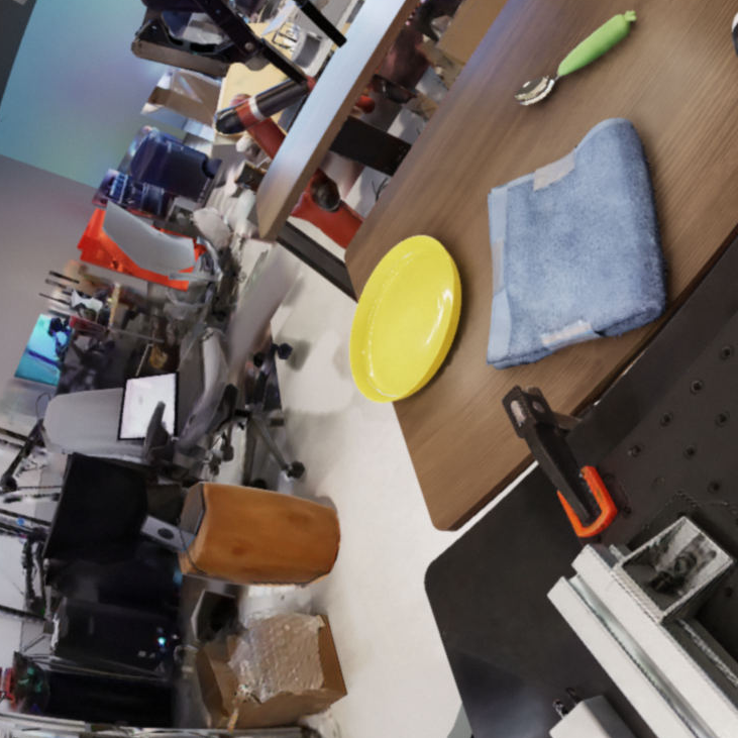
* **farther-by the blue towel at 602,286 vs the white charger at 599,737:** 5 inches
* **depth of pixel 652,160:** 16 inches
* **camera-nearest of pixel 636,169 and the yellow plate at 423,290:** Pixel 636,169
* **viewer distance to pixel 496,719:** 14 inches
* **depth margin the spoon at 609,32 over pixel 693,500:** 6 inches
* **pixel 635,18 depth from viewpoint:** 16 inches
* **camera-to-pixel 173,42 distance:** 12 inches
